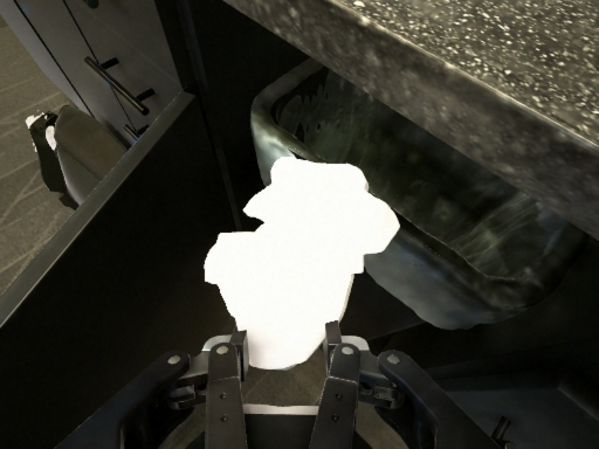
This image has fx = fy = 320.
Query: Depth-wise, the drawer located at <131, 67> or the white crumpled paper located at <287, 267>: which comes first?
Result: the white crumpled paper
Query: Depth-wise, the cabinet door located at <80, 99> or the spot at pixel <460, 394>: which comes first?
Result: the spot at pixel <460, 394>
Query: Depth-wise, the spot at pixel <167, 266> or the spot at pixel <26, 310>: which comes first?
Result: the spot at pixel <26, 310>
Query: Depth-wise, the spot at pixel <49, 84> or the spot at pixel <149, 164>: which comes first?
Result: the spot at pixel <149, 164>
